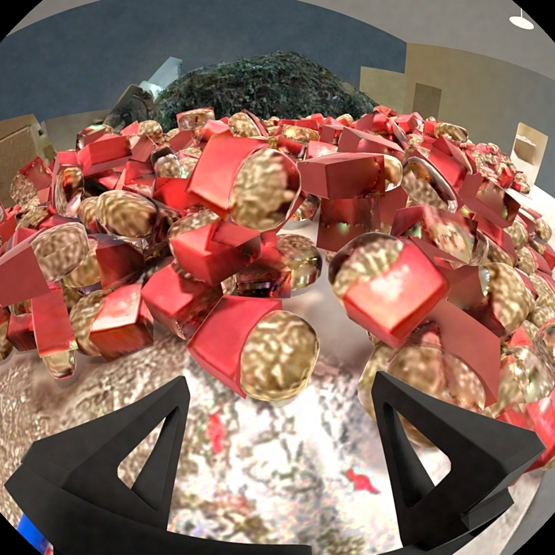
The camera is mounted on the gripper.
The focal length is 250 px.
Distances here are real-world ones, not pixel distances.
pixel 327,181 to pixel 48,326 dist	24.7 centimeters.
pixel 82,197 depth beyond pixel 478,290	7.0 centimeters.
far object pixel 162,478 vs pixel 327,181	Pixel 327,181.
pixel 48,326 observed depth	13.5 centimeters.
viewer distance to pixel 93,243	19.3 centimeters.
range to pixel 23,229	16.3 centimeters.
